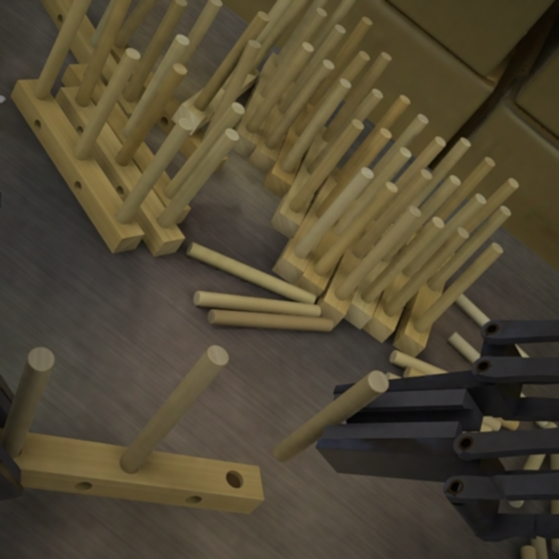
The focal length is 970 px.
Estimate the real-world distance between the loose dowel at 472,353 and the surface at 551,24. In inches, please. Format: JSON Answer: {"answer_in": 19.1}
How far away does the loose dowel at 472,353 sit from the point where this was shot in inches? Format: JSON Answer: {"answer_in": 28.0}
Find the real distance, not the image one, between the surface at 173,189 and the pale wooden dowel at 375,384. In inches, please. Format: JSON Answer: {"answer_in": 11.4}
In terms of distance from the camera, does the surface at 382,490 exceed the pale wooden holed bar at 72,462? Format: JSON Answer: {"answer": true}
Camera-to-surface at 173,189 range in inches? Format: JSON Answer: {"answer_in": 24.7}
